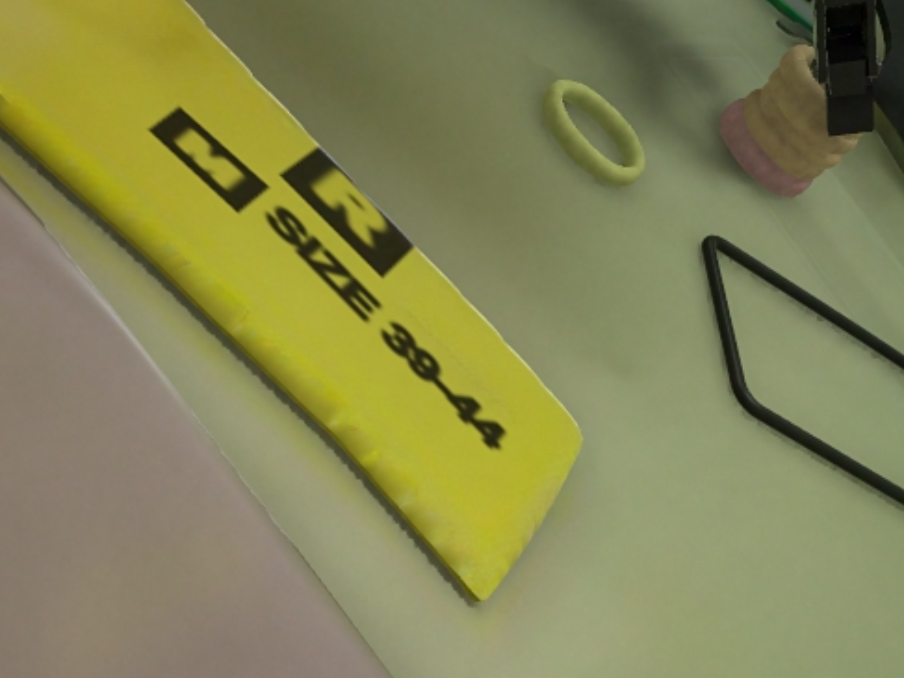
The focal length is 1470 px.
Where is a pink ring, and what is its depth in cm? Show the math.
Location: (732, 117)
Edges: (723, 110), (796, 196)
Span in pixels = sqrt((796 - 723)**2 + (196 - 110)**2) = 113 px
Real span ~ 4.1 cm
Distance = focal length * real span / span in pixels = 1470 * 4.1 / 113 = 53.3 cm
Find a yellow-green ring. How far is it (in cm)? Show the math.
Location: (620, 177)
Edges: (547, 88), (638, 178)
Span in pixels = sqrt((638 - 547)**2 + (178 - 88)**2) = 128 px
Real span ~ 4.0 cm
Distance = focal length * real span / span in pixels = 1470 * 4.0 / 128 = 45.9 cm
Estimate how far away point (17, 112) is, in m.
0.297
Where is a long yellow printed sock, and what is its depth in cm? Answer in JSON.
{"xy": [143, 104], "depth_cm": 32.0}
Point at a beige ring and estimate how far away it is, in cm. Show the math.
Location: (800, 116)
Edges: (768, 80), (846, 152)
Span in pixels = sqrt((846 - 768)**2 + (152 - 80)**2) = 106 px
Real span ~ 3.8 cm
Distance = focal length * real span / span in pixels = 1470 * 3.8 / 106 = 52.7 cm
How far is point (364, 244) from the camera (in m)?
0.342
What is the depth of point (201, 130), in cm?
32.8
